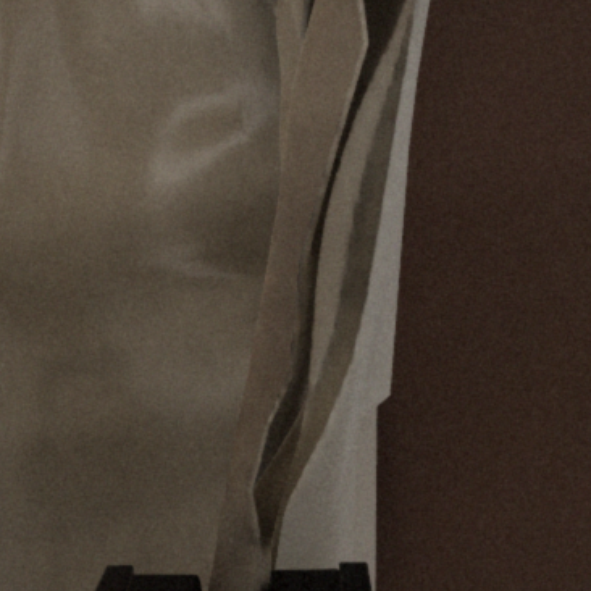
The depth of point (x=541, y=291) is 17.1 inches.
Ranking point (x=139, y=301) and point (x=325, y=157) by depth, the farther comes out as point (x=139, y=301).
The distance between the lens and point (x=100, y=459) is 15.2 inches.
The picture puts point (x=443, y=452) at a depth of 17.2 inches.
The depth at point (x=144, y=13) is 14.5 inches.
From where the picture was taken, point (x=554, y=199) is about 16.9 inches away.
